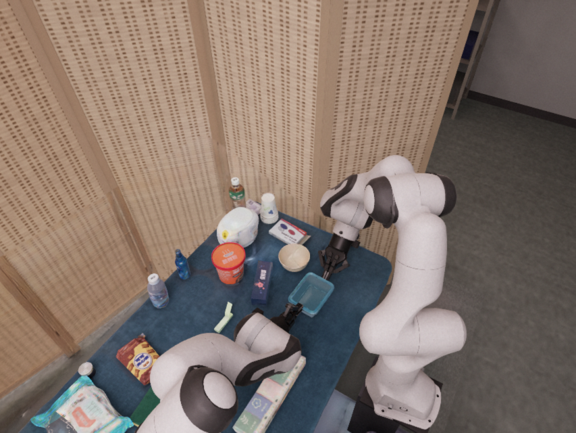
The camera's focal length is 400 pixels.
depth at the paper cup at pixel (267, 210) (metres): 1.63
dist the paper cup at pixel (267, 210) to the beige bowl at pixel (289, 254) (metres): 0.22
nearest pick (the beige bowl at pixel (289, 254), point (86, 229)): beige bowl at pixel (289, 254)
